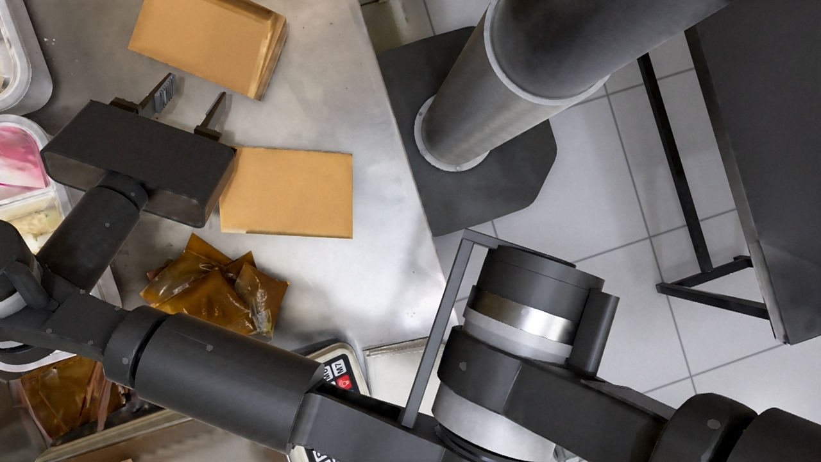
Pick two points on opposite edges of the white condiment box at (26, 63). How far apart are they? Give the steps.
Physical size ~ 11.6 cm
Endpoints: (26, 10), (26, 113)
Apparent size = 113 - 10 = 103 px
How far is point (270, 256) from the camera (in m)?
0.670
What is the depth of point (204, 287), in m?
0.630
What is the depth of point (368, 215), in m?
0.678
